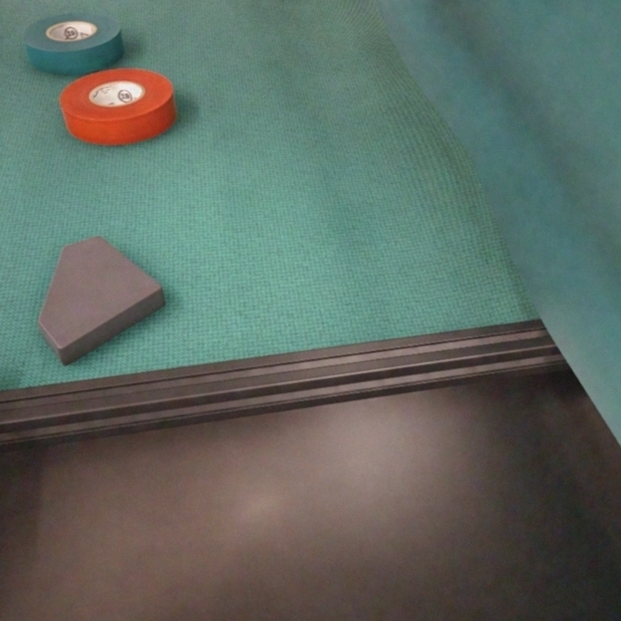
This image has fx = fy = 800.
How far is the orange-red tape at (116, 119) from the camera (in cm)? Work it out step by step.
Actual span ≈ 7.2 cm
Edge pixels: (63, 116), (174, 97)
Span in pixels = √((174 - 63)² + (116 - 97)²) = 113 px
Distance = focal length × actual span / span in pixels = 800 × 7.2 / 113 = 51.0 cm
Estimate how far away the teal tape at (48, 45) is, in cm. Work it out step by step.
Actual span ≈ 7.1 cm
Edge pixels: (26, 53), (122, 34)
Span in pixels = √((122 - 26)² + (53 - 34)²) = 98 px
Distance = focal length × actual span / span in pixels = 800 × 7.1 / 98 = 58.0 cm
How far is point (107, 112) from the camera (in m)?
0.531
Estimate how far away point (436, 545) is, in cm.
32.4
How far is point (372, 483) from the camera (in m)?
0.345
